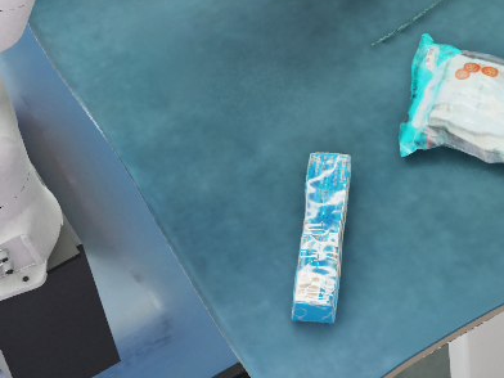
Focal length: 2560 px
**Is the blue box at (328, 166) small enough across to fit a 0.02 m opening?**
no

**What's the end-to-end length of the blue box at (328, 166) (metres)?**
around 0.21 m

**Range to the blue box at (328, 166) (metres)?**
around 3.08 m

